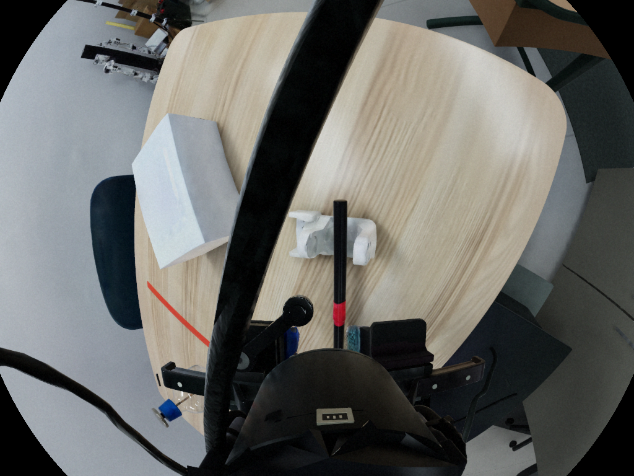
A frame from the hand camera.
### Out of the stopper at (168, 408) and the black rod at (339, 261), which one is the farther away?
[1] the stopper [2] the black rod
[1]

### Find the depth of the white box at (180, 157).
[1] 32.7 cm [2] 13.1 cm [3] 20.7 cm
[3]

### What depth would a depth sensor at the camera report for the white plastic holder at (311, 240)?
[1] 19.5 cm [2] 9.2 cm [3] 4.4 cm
[1]

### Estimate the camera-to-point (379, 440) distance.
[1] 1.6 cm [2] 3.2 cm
[2]

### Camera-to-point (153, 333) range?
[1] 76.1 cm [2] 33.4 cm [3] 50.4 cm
[3]

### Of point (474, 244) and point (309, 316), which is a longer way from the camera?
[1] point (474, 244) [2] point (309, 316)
[1]

